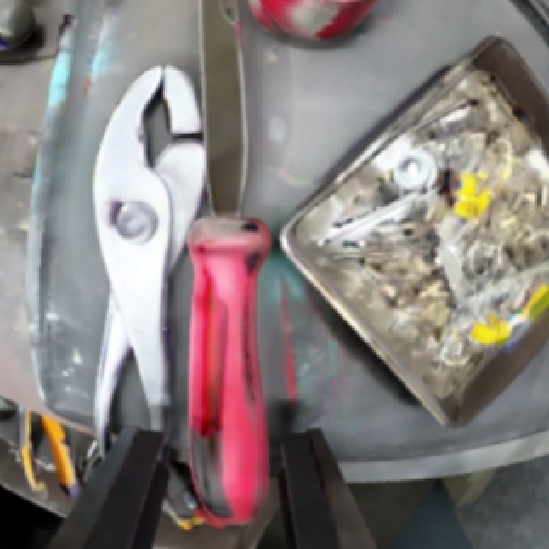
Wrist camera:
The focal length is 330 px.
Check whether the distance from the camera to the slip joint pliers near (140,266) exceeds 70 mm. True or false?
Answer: True
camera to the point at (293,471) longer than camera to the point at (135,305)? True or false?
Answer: False
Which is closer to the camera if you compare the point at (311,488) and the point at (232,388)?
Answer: The point at (311,488)
